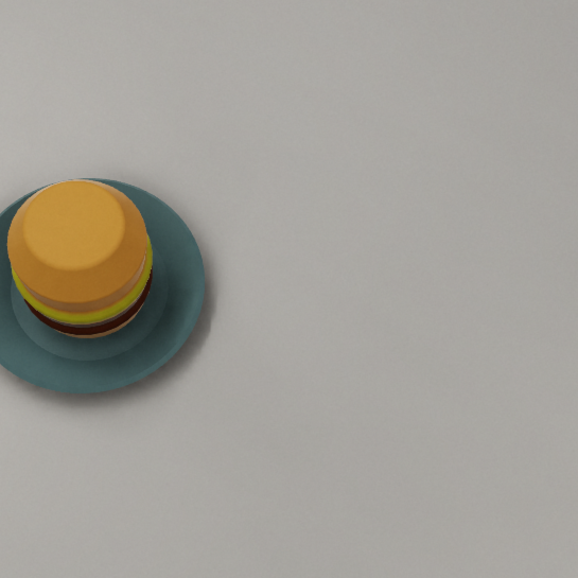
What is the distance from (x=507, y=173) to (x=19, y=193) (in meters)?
0.245

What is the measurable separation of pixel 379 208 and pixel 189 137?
0.100m

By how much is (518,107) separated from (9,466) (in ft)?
1.020

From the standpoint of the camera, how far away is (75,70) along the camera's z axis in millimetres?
323

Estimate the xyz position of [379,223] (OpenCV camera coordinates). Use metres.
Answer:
(0.044, -0.032, 0.324)

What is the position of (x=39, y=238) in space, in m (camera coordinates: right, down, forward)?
(-0.085, -0.017, 0.220)

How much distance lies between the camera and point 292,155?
32.8 cm

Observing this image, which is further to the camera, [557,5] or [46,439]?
[557,5]

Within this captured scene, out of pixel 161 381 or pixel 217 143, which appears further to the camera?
pixel 217 143

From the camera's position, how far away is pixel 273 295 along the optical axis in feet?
0.984

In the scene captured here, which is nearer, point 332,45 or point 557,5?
point 332,45

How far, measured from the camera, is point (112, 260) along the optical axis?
0.226 metres

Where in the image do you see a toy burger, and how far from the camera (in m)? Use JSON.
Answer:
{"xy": [66, 284], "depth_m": 0.223}

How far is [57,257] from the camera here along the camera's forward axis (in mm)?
219

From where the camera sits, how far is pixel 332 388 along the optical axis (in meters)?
0.290

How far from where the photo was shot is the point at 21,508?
0.250 metres

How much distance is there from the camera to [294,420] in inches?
11.10

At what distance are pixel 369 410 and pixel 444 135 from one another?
155mm
